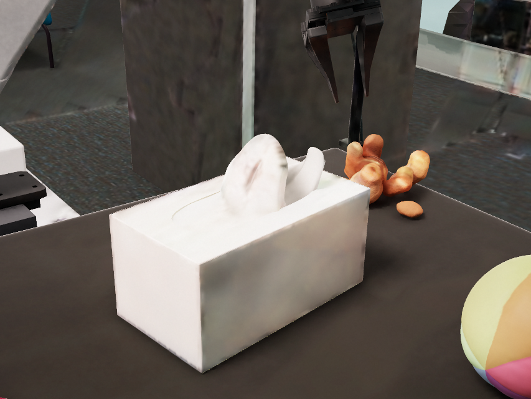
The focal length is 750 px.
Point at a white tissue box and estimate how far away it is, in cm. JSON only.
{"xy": [168, 257], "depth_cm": 57.1}
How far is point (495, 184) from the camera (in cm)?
237.8
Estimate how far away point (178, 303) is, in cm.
58.0
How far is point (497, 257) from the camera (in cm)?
77.5
